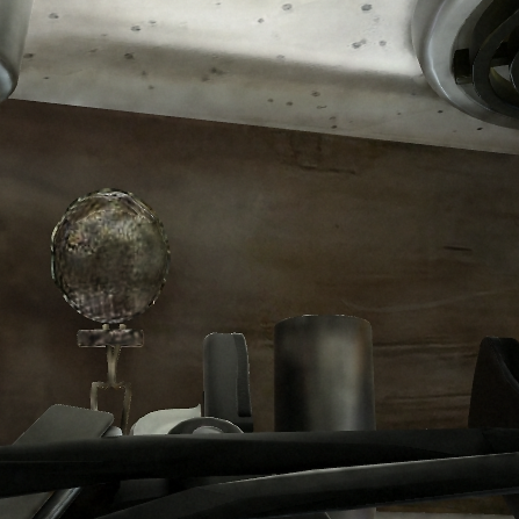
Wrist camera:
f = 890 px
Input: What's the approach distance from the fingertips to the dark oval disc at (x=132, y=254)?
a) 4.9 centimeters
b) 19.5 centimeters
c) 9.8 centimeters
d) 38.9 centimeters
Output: c
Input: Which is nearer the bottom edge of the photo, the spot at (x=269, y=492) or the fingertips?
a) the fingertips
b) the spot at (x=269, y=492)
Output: b
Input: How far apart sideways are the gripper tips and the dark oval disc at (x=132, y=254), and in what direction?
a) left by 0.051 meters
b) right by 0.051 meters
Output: a
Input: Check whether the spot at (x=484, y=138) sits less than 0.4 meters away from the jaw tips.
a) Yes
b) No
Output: a
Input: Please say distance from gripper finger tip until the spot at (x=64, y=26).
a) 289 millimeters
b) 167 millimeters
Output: b
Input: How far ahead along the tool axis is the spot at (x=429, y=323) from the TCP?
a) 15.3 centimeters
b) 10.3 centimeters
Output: a
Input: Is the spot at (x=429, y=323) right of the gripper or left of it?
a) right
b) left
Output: a
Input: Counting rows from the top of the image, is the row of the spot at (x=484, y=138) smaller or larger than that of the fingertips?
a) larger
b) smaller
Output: b
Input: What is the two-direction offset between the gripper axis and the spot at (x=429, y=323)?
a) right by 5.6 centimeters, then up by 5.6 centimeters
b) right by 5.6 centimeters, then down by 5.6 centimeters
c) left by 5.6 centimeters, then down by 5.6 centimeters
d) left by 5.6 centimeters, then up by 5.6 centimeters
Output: b
